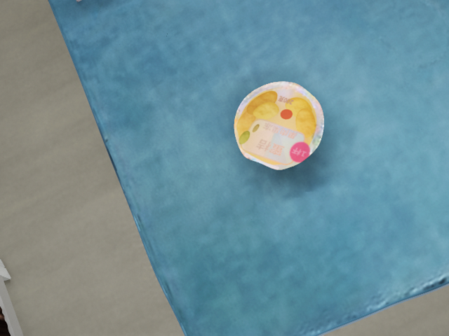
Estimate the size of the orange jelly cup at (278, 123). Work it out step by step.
Real span ~ 9.1 cm
Opposite edges: (238, 107), (320, 140)
Span in the image = sqrt((320 - 238)**2 + (140 - 107)**2) = 88 px
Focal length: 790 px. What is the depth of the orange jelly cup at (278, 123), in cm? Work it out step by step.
Distance = focal length * real span / span in the image = 790 * 9.1 / 88 = 81.7 cm
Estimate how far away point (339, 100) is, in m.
0.834
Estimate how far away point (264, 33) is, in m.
0.872
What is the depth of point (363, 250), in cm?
78.5
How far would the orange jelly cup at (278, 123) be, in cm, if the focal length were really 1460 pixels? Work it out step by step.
Distance = focal length * real span / span in the image = 1460 * 9.1 / 88 = 151.0 cm
